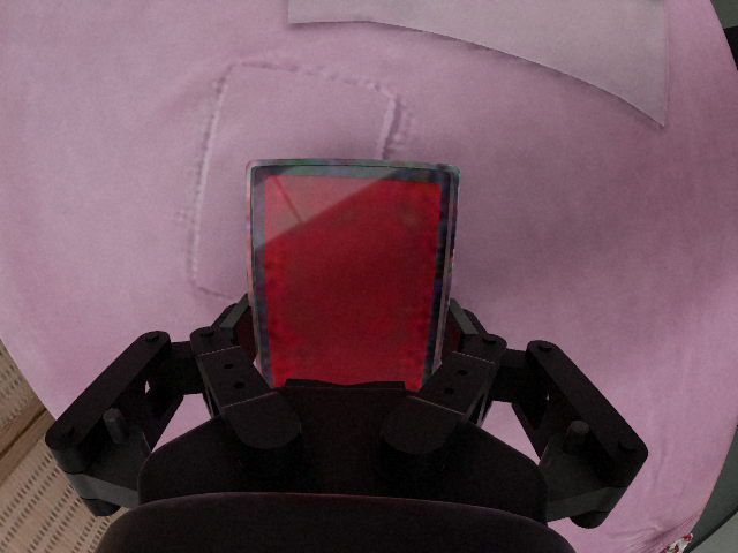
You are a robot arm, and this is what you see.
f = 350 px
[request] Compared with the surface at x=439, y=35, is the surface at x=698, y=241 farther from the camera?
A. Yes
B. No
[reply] A.
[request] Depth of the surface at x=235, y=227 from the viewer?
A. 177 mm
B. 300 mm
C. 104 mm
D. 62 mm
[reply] A.
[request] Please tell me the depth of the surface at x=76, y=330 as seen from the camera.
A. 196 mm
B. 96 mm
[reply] A.
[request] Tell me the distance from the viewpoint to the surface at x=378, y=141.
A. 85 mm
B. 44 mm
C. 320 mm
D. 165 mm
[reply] D.
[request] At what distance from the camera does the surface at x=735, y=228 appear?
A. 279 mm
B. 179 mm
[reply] B.
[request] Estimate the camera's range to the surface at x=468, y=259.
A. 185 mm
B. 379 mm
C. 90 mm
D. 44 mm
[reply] A.
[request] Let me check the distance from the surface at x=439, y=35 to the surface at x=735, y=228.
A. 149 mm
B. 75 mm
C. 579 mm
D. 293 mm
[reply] D.
